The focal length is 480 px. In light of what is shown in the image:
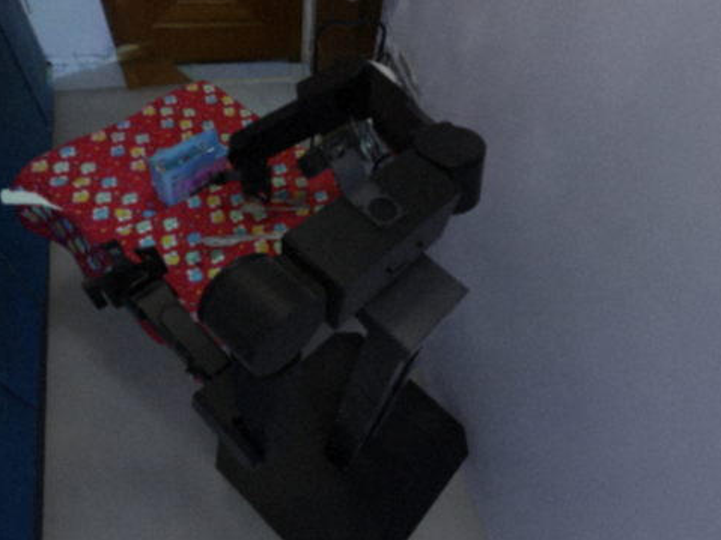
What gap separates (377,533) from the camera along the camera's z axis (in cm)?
136.7

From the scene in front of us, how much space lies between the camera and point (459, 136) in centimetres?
77.6

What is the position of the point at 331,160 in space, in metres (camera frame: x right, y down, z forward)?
(-0.036, -0.147, 0.644)

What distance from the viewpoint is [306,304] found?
575 mm

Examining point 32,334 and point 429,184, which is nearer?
point 429,184

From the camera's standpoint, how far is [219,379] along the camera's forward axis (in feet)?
2.833

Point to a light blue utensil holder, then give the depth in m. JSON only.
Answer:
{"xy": [166, 190], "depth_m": 1.246}

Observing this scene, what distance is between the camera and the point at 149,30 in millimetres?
2325

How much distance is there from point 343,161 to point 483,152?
0.787ft

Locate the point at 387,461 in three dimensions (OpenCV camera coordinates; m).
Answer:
(0.088, 0.592, 1.477)

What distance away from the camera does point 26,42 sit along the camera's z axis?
208.6 cm

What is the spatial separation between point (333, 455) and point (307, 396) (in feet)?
0.757

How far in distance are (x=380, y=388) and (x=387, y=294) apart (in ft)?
0.742

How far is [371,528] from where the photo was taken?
1.372 m

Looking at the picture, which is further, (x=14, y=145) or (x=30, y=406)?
(x=14, y=145)

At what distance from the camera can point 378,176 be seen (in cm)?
69.5

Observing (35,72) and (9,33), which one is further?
(35,72)

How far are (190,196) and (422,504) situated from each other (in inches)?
43.56
